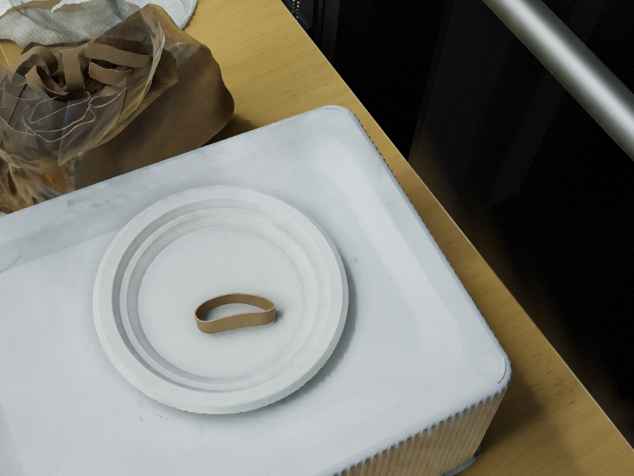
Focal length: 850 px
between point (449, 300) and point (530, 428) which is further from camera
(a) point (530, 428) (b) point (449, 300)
a
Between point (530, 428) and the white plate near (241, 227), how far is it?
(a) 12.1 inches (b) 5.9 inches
a
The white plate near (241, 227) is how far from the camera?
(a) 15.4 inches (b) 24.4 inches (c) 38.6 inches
b
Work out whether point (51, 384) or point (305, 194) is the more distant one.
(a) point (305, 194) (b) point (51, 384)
a
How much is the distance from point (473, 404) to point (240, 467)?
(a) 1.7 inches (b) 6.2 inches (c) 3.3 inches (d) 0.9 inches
b
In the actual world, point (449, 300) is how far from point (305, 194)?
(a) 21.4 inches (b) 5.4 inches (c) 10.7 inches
b
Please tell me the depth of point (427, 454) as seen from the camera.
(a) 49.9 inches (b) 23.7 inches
b
